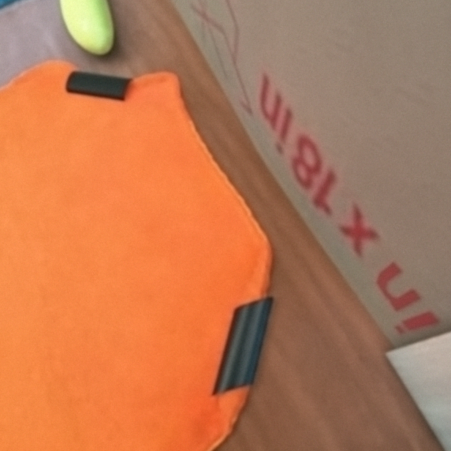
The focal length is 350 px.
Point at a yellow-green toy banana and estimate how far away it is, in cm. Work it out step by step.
Location: (85, 6)
Opposite edges: (66, 22), (109, 11)
Span in the image = √((109 - 66)² + (22 - 11)²) = 44 px
True span ≈ 3.1 cm
Depth = focal length × true span / span in the image = 350 × 3.1 / 44 = 24.7 cm
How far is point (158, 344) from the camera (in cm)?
19.7
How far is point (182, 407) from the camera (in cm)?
18.6
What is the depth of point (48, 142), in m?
0.245
